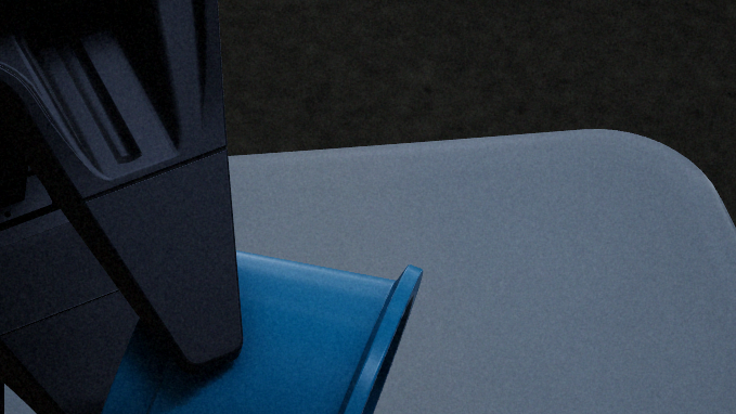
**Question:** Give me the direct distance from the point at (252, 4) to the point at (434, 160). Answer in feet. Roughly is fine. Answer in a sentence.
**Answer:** My estimate is 2 feet.

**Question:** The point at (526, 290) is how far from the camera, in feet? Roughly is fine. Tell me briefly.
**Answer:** Close to 5 feet.

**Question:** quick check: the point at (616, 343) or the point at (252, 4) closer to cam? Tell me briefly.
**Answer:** Should be the point at (616, 343).

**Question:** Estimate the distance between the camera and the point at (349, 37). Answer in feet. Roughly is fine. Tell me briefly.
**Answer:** 7 feet, roughly.

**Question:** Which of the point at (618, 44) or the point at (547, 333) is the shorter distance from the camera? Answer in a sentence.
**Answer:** That's the point at (547, 333).

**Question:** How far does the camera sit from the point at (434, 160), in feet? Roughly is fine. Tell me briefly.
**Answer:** About 5 feet.

